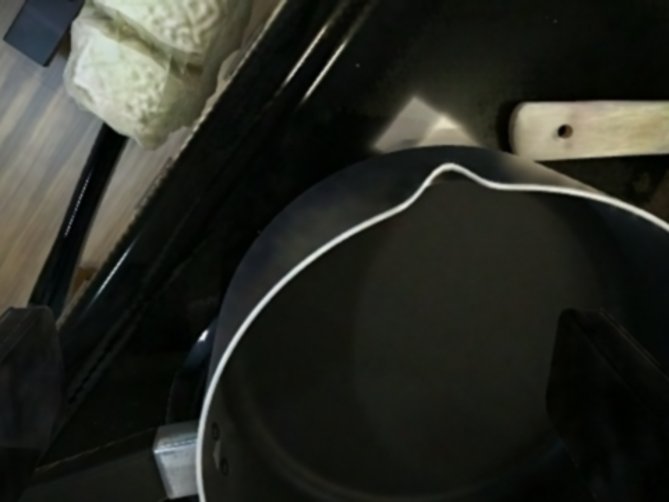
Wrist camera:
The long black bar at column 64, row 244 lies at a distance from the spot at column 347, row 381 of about 19.2 cm.
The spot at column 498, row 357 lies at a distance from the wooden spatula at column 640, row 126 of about 12.8 cm.
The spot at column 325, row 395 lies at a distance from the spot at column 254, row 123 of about 13.8 cm.
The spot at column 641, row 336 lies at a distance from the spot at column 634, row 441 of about 23.8 cm.
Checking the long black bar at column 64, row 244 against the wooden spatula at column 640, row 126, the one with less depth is the wooden spatula.
